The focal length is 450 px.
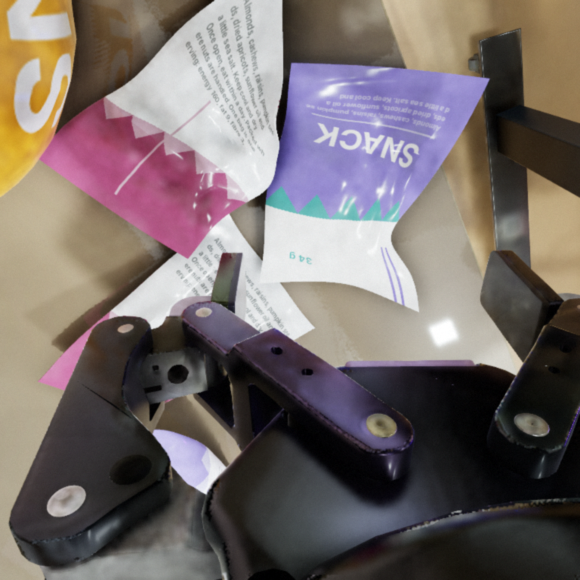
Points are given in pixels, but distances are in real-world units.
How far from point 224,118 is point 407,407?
0.126 meters

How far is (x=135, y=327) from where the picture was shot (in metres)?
0.110

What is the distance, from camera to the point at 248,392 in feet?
0.319

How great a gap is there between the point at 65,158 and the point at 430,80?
0.142 metres

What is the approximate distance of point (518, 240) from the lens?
1.110m

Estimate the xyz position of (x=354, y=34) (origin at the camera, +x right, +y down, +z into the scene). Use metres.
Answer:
(0.024, -0.096, 0.171)

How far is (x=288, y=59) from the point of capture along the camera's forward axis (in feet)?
0.573

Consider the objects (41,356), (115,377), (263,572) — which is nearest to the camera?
(263,572)

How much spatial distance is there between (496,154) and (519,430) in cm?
107.7

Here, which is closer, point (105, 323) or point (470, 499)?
point (470, 499)

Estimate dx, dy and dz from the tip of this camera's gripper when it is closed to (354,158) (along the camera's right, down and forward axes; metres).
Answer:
(-0.001, -0.040, 0.004)

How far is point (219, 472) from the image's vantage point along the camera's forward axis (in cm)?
25.8

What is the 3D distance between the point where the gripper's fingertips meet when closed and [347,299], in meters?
0.057

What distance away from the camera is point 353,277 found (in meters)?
0.213

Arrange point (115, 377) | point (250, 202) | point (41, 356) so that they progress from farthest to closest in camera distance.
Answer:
point (41, 356)
point (250, 202)
point (115, 377)

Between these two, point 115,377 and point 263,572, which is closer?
point 263,572

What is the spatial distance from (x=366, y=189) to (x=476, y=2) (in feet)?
3.317

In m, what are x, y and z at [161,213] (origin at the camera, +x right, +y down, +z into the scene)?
(-0.051, -0.030, 0.179)

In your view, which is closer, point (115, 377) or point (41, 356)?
point (115, 377)

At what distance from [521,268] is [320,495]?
4.17 inches

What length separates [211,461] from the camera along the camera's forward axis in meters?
0.249

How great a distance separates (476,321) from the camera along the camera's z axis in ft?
0.773

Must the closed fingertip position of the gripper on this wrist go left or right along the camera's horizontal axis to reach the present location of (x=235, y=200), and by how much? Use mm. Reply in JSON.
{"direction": "left", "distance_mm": 48}

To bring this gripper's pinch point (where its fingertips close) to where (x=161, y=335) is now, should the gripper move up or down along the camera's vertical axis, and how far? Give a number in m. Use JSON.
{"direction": "down", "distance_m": 0.023}

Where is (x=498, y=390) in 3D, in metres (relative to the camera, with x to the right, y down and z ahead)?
(0.043, 0.021, 0.093)

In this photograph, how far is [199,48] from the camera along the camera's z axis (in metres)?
0.159

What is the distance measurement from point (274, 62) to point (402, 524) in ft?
0.499
